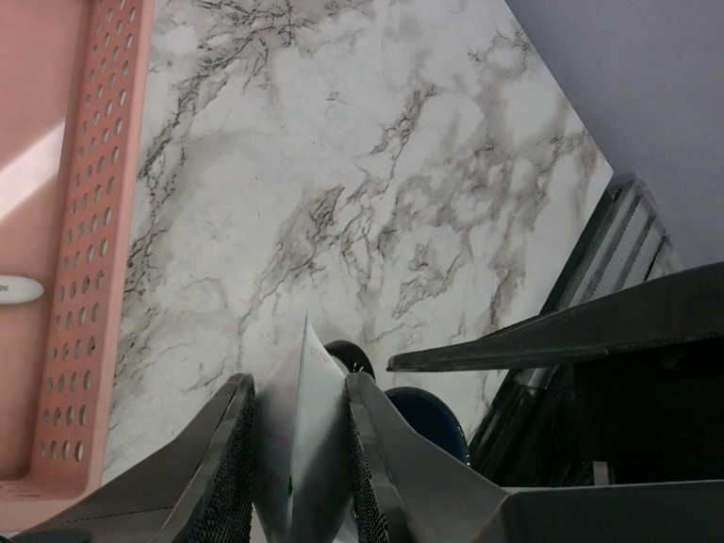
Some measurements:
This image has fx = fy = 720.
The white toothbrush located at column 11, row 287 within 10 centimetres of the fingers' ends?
No
